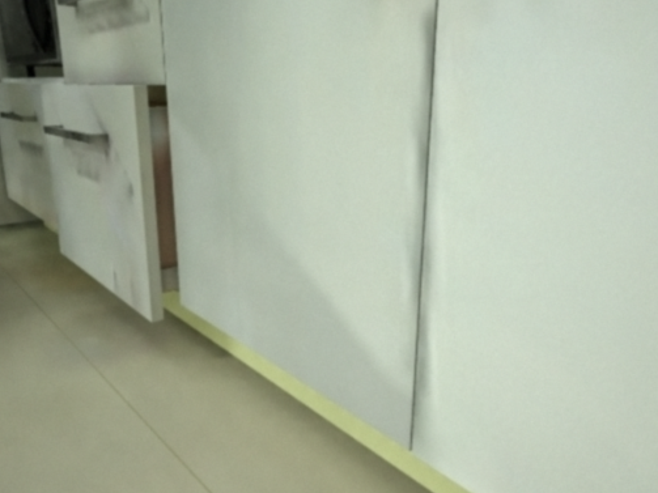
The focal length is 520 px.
### What distance separates the drawer at <98, 1> from the camera? Report lengths in centimetres. Use a full sentence.
The z-distance from the camera to the drawer at <98, 1> is 84.3 cm.

### What's the camera's distance to point <642, 258>? Report lengths in centimetres. Use a full sentence.
Point <642, 258> appears at a camera distance of 30.0 cm.

### How far is point <625, 13> from me, looking through this camera? Report lengths in centimetres. Use a full sentence.
Point <625, 13> has a depth from the camera of 28.2 cm.

### what depth is point <228, 37> at
Report lengths in centimetres. Use a full sentence.
Point <228, 37> lies at roughly 58.4 cm from the camera.

### The drawer at <98, 1> and the cabinet door at <276, 43>: distance? Report lengths in centimetres. Use a full sentence.
As the crow flies, the drawer at <98, 1> to the cabinet door at <276, 43> is 49.2 cm.

### Tell me the distance between point <100, 315> and point <349, 0>. Report lengths in centimetres. Use a full sentence.
From point <100, 315> to point <349, 0> it is 83.7 cm.

### How far do you reckon point <625, 13> is from point <642, 258>? Report lengths in centimetres. Use a full sentence.
The direct distance between point <625, 13> and point <642, 258> works out to 14.0 cm.

### Roughly how far is point <228, 37> from point <262, 32> in the actual scene? Report lengths in centimetres. Use a full sentence.
The segment joining point <228, 37> and point <262, 32> has a length of 6.7 cm.

